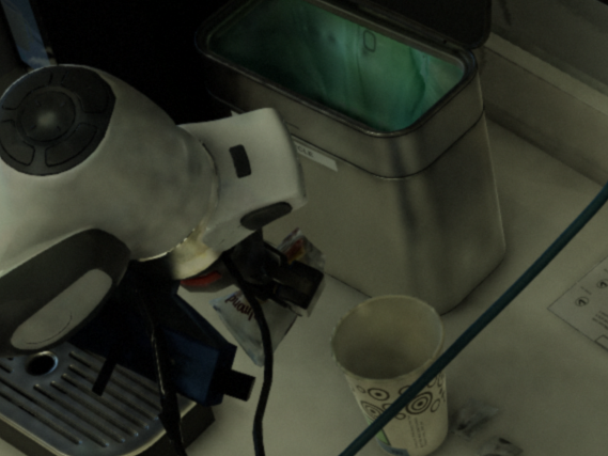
Give the depth of the spot at (480, 254) relative to the camera. (in feet) Answer in JSON.
=> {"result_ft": 5.5}
Please identify which of the spot at (424, 441) and the spot at (137, 341) is nearest the camera. Answer in JSON.
=> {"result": "spot at (137, 341)"}
I need the actual distance from the spot at (99, 316) to the spot at (31, 111), not the on-screen one. (in feet) Answer in JSON.
=> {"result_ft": 0.6}
The spot at (99, 316) — depth in feet? Answer in JSON.
=> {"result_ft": 4.1}
